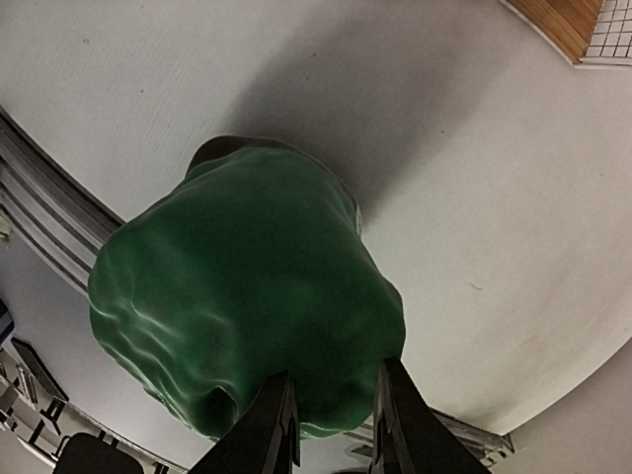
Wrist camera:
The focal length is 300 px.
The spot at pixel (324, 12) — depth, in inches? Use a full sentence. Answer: The distance from the camera to the spot at pixel (324, 12) is 5.9 inches.
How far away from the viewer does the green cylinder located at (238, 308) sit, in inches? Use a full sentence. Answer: Judging by eye, the green cylinder located at (238, 308) is 2.7 inches from the camera.
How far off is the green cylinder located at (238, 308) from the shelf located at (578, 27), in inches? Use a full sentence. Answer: The shelf located at (578, 27) and the green cylinder located at (238, 308) are 10.9 inches apart.
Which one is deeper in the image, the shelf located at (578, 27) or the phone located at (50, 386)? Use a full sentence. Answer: Depth comparison of the phone located at (50, 386) and the shelf located at (578, 27): the farther is the phone.
